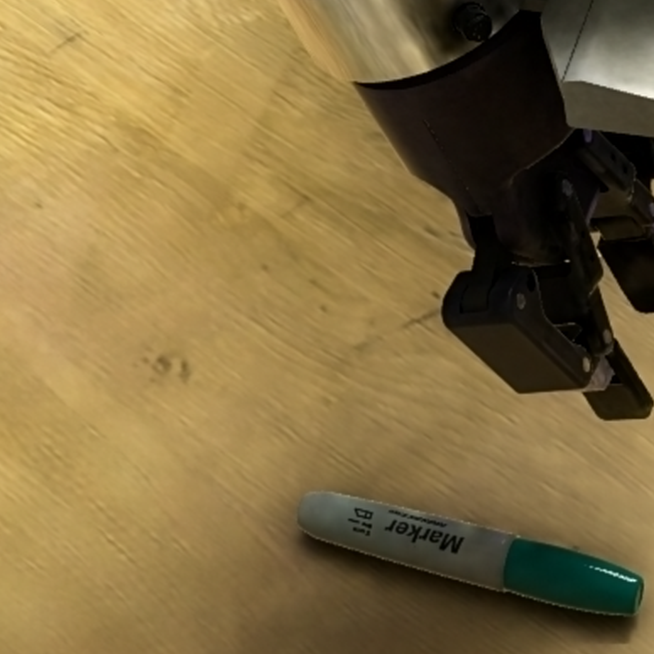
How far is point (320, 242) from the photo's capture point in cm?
142.4

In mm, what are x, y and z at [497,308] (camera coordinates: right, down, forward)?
(56, -6, 1127)

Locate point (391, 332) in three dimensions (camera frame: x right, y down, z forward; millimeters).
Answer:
(26, 2, 1386)

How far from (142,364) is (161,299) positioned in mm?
35

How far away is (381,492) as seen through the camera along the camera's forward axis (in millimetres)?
1331

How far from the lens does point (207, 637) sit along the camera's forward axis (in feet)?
4.249

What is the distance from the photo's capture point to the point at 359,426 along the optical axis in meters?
1.355

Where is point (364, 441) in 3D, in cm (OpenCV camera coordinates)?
(1.5, 4.5, 134.9)

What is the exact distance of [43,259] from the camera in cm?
143.7

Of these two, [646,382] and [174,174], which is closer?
[646,382]

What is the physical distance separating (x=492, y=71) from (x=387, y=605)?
0.270m

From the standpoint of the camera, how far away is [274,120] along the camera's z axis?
147.5 centimetres

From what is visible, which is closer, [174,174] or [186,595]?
[186,595]

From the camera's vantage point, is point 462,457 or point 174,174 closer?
point 462,457

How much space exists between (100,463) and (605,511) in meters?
0.202

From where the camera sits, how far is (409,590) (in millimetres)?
1298

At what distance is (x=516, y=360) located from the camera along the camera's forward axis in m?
1.153

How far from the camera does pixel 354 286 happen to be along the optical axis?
4.609ft

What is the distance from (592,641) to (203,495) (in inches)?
6.67

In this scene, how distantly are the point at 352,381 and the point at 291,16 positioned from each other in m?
0.298

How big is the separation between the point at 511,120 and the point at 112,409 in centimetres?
31.7
